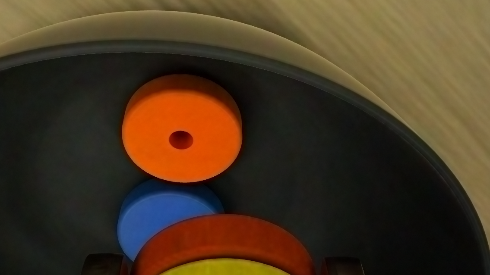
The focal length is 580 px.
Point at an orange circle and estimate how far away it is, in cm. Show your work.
Pixel: (178, 147)
Opposite edges: (121, 128), (241, 128)
Size in pixels = 241 − 121 = 120 px
Real size ≈ 3.6 cm
Distance from the camera = focal length × real size ÷ size in pixels = 580 × 3.6 ÷ 120 = 17.4 cm
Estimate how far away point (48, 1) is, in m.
0.171
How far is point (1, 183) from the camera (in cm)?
19.6
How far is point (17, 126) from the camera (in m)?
0.186
